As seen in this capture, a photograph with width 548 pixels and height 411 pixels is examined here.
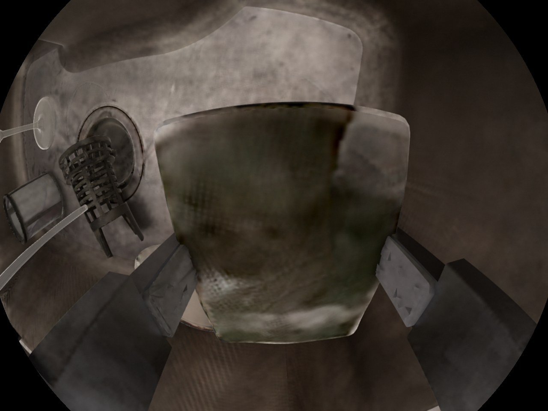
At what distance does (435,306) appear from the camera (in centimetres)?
2.9

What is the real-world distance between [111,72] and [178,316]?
239 millimetres

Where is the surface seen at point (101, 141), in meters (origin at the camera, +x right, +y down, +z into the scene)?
(-0.176, -0.066, 0.142)

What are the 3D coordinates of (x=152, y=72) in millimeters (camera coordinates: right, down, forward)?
(-116, -126, 135)

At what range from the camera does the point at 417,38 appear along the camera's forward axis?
91 millimetres

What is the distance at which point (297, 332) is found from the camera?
0.234 ft

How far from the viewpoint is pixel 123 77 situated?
0.131 m

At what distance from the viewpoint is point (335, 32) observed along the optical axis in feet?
0.419

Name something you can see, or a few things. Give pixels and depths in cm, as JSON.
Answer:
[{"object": "dark grey cage filter", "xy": [124, 206], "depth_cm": 16.7}, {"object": "grey see-through cylinder", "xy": [50, 195], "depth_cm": 15.2}]

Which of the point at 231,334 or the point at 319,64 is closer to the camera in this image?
the point at 231,334

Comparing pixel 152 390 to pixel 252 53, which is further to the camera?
pixel 252 53

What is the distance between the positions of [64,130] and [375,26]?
1.233ft

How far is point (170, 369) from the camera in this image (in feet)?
0.461

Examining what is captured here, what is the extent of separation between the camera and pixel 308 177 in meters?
0.044

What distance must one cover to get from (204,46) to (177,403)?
0.338 m

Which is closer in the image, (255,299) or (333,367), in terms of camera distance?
(255,299)

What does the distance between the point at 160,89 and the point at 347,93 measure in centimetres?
17.5

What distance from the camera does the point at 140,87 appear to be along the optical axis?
0.139 metres
